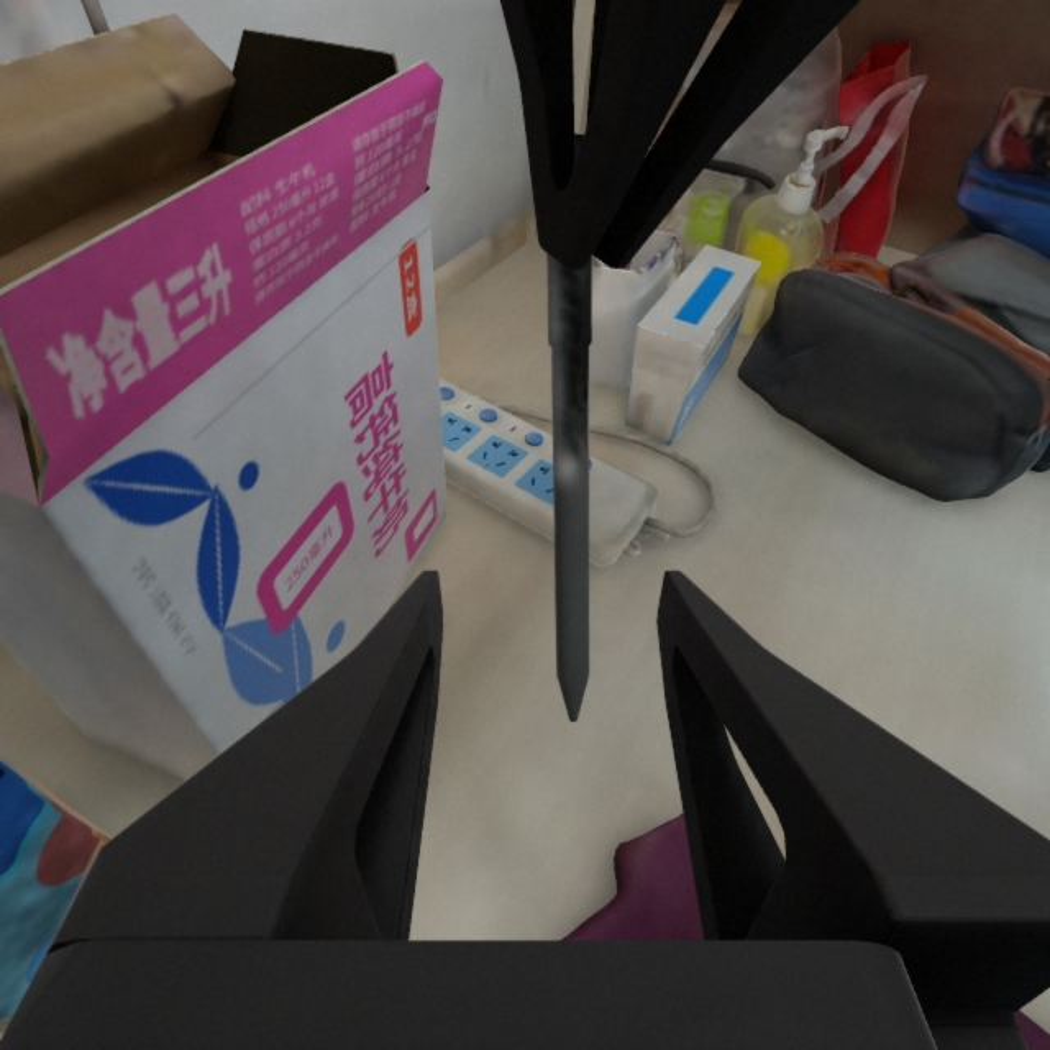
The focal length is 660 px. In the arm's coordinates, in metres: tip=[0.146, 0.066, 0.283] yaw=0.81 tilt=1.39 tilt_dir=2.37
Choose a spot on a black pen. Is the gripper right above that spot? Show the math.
Black pen: pixel (566, 292)
Spot straight below the gripper: (505, 893)
Gap right in the image ≈ 0.003 m
Gap up in the image ≈ 0.065 m
Image right, in the arm's axes = (cos(yaw), sin(yaw)) = (cos(0.81), sin(0.81)) = (0.689, 0.724)
Image up, in the arm's axes = (-sin(yaw), cos(yaw)) = (-0.724, 0.689)
Move = gap right · image right + gap up · image up = 0.003 · (0.689, 0.724) + 0.065 · (-0.724, 0.689) = (-0.045, 0.047) m
Goal = tip + move = (0.146, 0.066) + (-0.045, 0.047) = (0.101, 0.113) m
Length of the move = √((-0.045)² + 0.047²) = 0.065 m
Lined up (within 0.02 m)? 0.065 ≥ 0.02, so no
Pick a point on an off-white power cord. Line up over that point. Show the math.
Off-white power cord: pixel (683, 534)
Spot straight below the gripper: (505, 893)
Gap right in the image ≈ 0.116 m
Gap up in the image ≈ 0.220 m
Image right, in the arm's axes = (cos(yaw), sin(yaw)) = (cos(0.81), sin(0.81)) = (0.689, 0.724)
Image up, in the arm's axes = (-sin(yaw), cos(yaw)) = (-0.724, 0.689)
Move = gap right · image right + gap up · image up = 0.116 · (0.689, 0.724) + 0.220 · (-0.724, 0.689) = (-0.079, 0.236) m
Goal = tip + move = (0.146, 0.066) + (-0.079, 0.236) = (0.067, 0.302) m
Length of the move = √((-0.079)² + 0.236²) = 0.249 m
Already lined up (within 0.02 m)? 0.249 ≥ 0.02, so no
